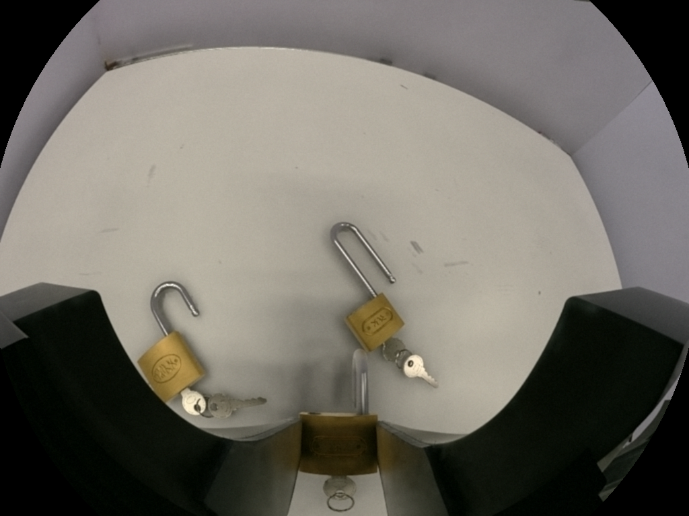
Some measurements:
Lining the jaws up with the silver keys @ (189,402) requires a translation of 8.7 centimetres to the left and 1.0 centimetres down.
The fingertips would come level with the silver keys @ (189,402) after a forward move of 0.6 centimetres.
